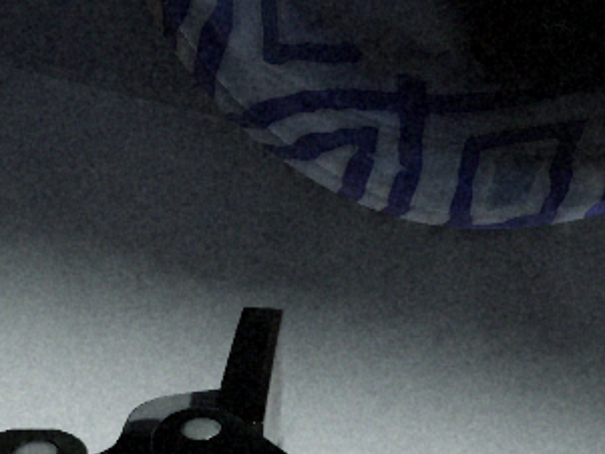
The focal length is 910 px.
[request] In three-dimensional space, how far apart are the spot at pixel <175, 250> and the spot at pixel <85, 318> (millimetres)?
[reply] 30 mm.
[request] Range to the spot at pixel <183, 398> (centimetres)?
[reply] 12.9 cm.
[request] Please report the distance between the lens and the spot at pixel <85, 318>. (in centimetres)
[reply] 23.0 cm.
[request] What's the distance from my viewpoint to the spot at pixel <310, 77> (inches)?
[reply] 7.3 in.
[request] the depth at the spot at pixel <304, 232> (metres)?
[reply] 0.222 m.
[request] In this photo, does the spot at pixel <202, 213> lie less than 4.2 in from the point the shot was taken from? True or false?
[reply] False.
